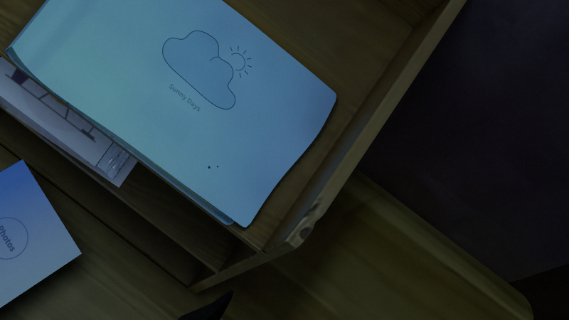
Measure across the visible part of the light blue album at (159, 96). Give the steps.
Actual size ~ 15.2 cm
Endpoints: (120, 145), (231, 7)
Size in the image = sqrt((231 - 120)**2 + (145 - 7)**2) = 177 px
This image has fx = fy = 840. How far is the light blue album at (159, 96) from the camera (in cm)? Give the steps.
Distance = focal length * actual size / size in the image = 840 * 15.2 / 177 = 72.1 cm
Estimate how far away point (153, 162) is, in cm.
66.5
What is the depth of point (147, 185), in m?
0.833
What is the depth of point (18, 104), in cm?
79.6
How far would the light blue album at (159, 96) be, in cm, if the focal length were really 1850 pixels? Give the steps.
Distance = focal length * actual size / size in the image = 1850 * 15.2 / 177 = 158.9 cm
